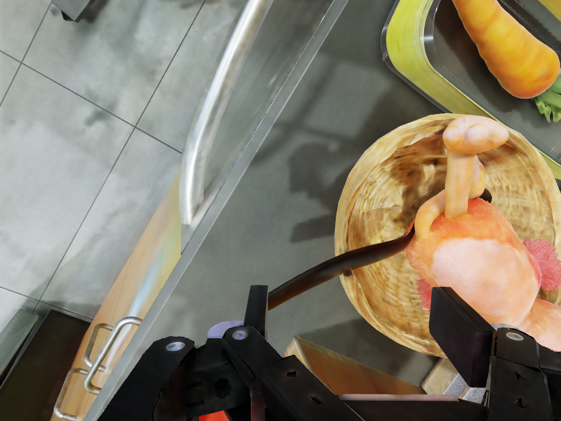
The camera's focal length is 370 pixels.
greater camera distance (the orange carrot at column 497, row 31, the drawer handle at column 111, row 336) ... the drawer handle
line length the dark brown spoon at column 390, row 250 to pixel column 75, row 161 ... 1.019 m
further back: pixel column 75, row 161 or the dark brown spoon at column 390, row 250 ... pixel column 75, row 161
